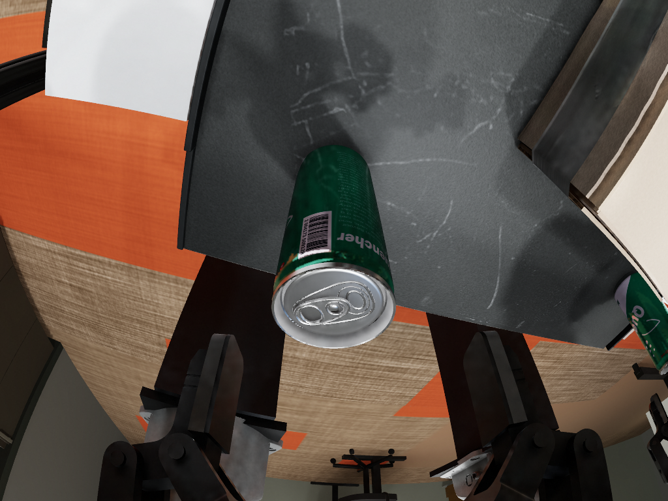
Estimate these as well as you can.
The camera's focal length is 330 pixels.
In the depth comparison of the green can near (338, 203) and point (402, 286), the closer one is the green can near (338, 203).
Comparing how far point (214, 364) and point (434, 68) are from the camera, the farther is point (434, 68).
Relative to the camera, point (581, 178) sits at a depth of 147 millimeters.
